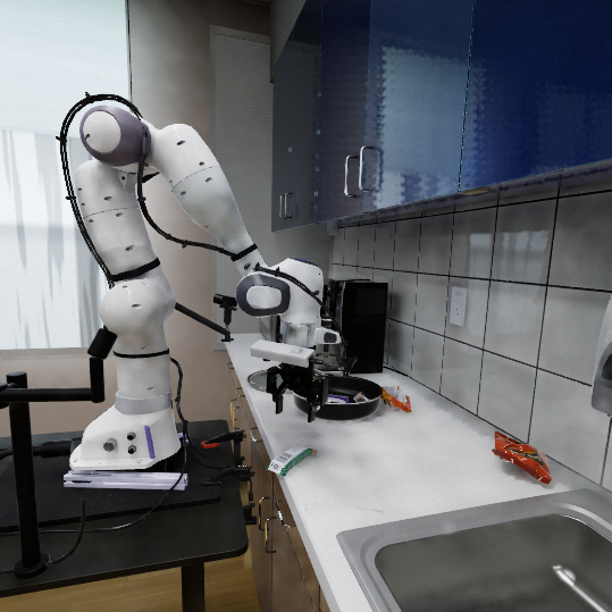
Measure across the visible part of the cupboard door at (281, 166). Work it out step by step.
Physical size ≈ 83.6 cm
Edge pixels: (281, 230), (282, 50)
Apparent size = √((282 - 281)² + (230 - 50)²) = 180 px
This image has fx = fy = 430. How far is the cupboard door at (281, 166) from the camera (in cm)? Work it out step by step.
Depth = focal length × physical size / apparent size = 430 × 83.6 / 180 = 199.7 cm
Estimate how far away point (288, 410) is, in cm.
126.2
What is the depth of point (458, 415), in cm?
127.6
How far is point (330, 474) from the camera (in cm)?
90.4
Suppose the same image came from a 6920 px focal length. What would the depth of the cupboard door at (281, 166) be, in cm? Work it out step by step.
Depth = focal length × physical size / apparent size = 6920 × 83.6 / 180 = 3214.0 cm
